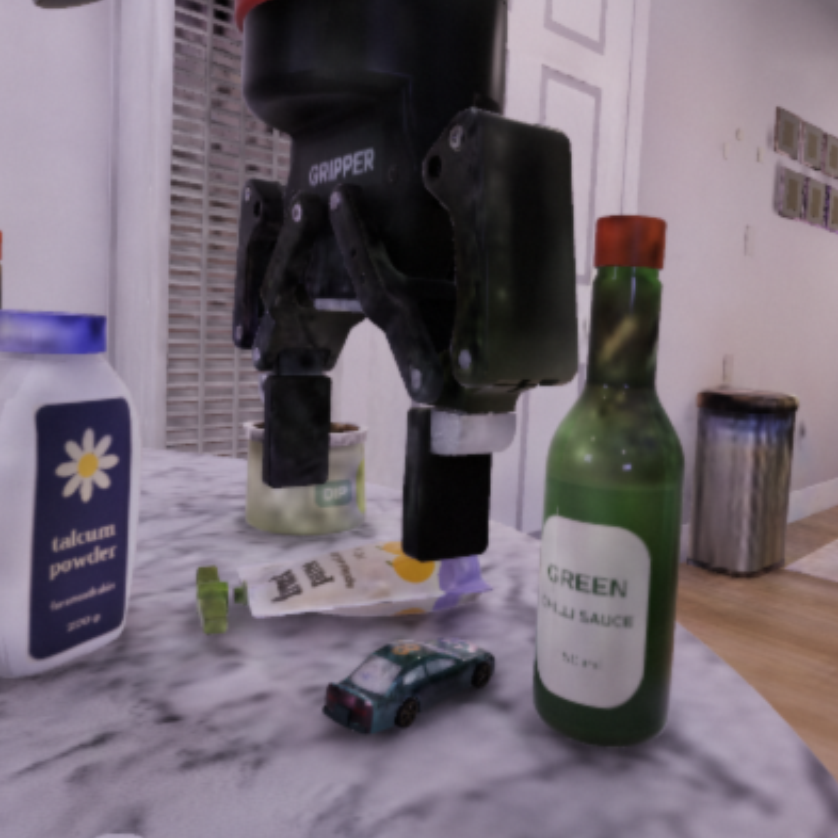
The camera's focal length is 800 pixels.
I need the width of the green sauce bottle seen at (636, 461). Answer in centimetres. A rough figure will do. 5 cm
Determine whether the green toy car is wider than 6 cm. no
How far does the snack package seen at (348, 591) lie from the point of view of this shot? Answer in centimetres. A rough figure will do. About 35 cm.
